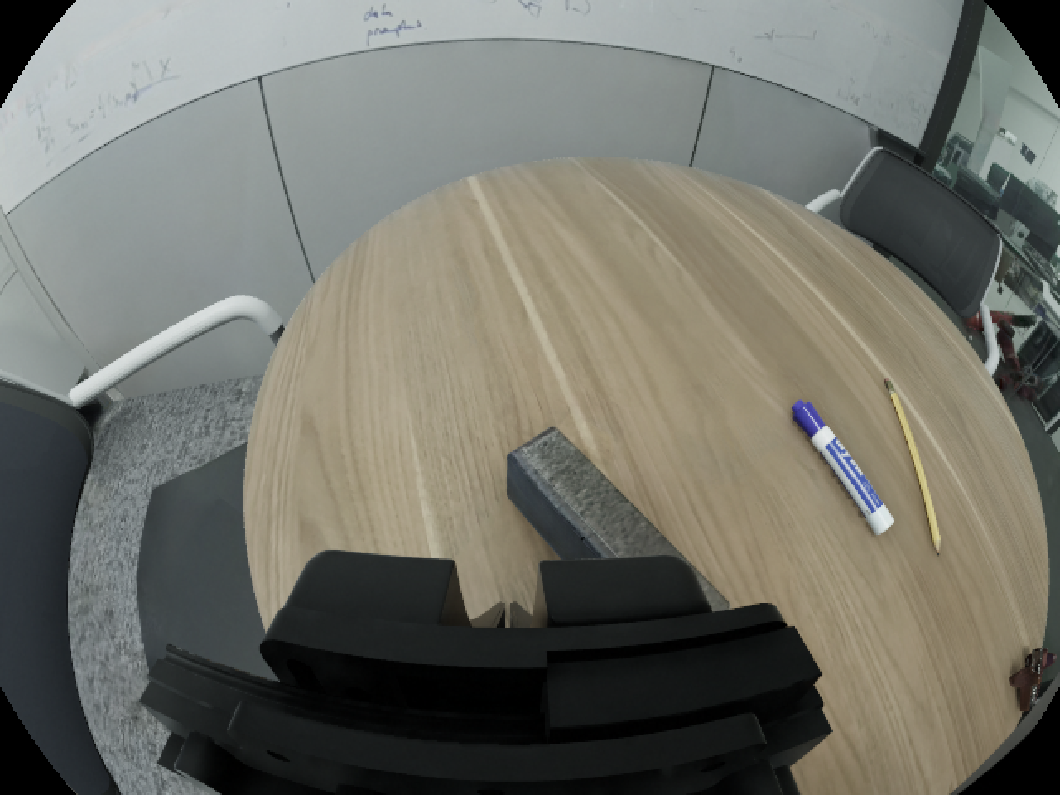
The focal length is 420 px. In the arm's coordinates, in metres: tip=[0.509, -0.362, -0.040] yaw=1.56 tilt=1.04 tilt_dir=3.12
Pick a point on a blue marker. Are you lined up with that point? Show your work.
Blue marker: at (868, 499)
Spot straight below the gripper: (508, 626)
Offset right in the image: about 0.251 m
Offset up in the image: about 0.048 m
Image right, in the arm's axes = (cos(yaw), sin(yaw)) = (cos(1.56), sin(1.56)) = (0.011, 1.000)
Image up, in the arm's axes = (-sin(yaw), cos(yaw)) = (-1.000, 0.011)
Move = offset right * image right + offset up * image up = 0.251 * (0.011, 1.000) + 0.048 * (-1.000, 0.011) = (-0.045, 0.252) m
New position = tip + move = (0.509, -0.362) + (-0.045, 0.252) = (0.464, -0.110) m
Length of the move = sqrt((-0.045)^2 + 0.252^2) = 0.256 m
Lined up (within 0.02 m)? 0.256 >= 0.02, so no
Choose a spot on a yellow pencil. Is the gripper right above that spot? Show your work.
Yellow pencil: at (931, 515)
Spot straight below the gripper: (508, 626)
Offset right in the image: about 0.341 m
Offset up in the image: about 0.026 m
Image right, in the arm's axes = (cos(yaw), sin(yaw)) = (cos(1.56), sin(1.56)) = (0.011, 1.000)
Image up, in the arm's axes = (-sin(yaw), cos(yaw)) = (-1.000, 0.011)
Move = offset right * image right + offset up * image up = 0.341 * (0.011, 1.000) + 0.026 * (-1.000, 0.011) = (-0.022, 0.341) m
New position = tip + move = (0.509, -0.362) + (-0.022, 0.341) = (0.487, -0.021) m
Length of the move = sqrt((-0.022)^2 + 0.341^2) = 0.342 m
Lined up (within 0.02 m)? 0.342 >= 0.02, so no
